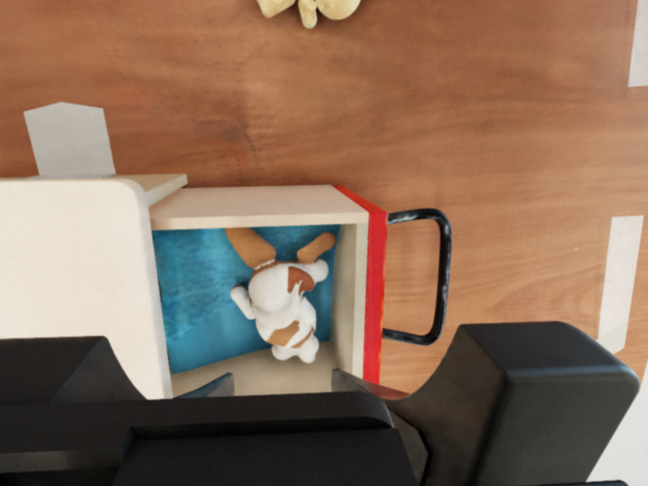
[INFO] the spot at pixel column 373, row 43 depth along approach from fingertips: 13 cm
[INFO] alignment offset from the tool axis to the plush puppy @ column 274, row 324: left: 0 cm, up: 1 cm
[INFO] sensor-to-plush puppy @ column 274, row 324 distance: 16 cm
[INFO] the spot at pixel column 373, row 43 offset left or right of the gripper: right: 7 cm
